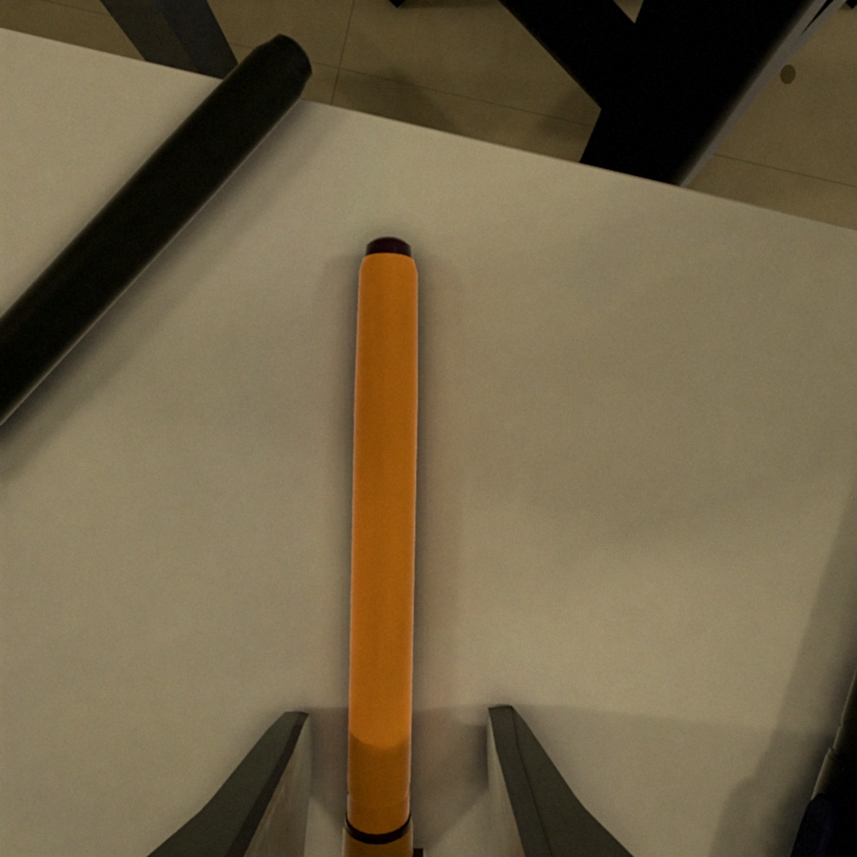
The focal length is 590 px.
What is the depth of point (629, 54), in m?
0.373
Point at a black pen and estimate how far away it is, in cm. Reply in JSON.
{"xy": [147, 209], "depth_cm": 9.3}
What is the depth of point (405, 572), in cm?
9.6
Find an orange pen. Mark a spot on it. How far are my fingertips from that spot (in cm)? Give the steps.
Where the fingertips would meet: pixel (404, 779), depth ≈ 10.4 cm
Orange pen: pixel (398, 351), depth ≈ 9.4 cm
Forward = object depth - fingertip depth = 9.4 - 10.4 = -1.0 cm
Right of the fingertips ≈ 0.0 cm
Down from the fingertips ≈ -7.5 cm
Distance = √(forward² + right² + down²) = √((-1.0)² + 0.0² + (-7.5)²) = 7.6 cm
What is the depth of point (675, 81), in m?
0.363
